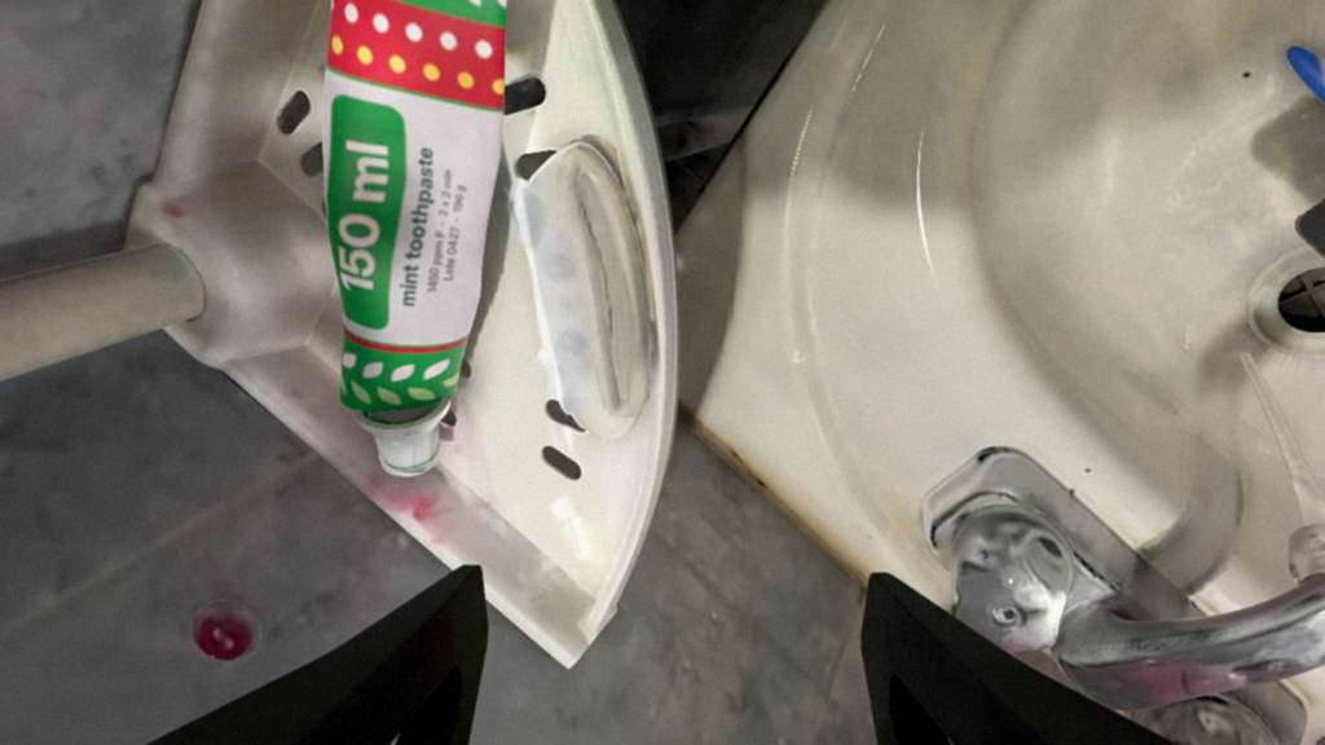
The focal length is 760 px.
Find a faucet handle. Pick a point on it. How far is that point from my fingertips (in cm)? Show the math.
Where the fingertips would meet: at (674, 601), depth ≈ 11.5 cm
Faucet handle: at (1018, 552), depth ≈ 28.4 cm
Ahead = object depth − fingertip depth = 28.4 − 11.5 = 16.9 cm
Right of the fingertips ≈ 13.2 cm
Down from the fingertips ≈ 3.3 cm
Distance = √(ahead² + right² + down²) = √(16.9² + 13.2² + 3.3²) = 21.7 cm
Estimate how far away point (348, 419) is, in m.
0.26
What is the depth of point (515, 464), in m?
0.26
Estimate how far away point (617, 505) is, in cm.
24.6
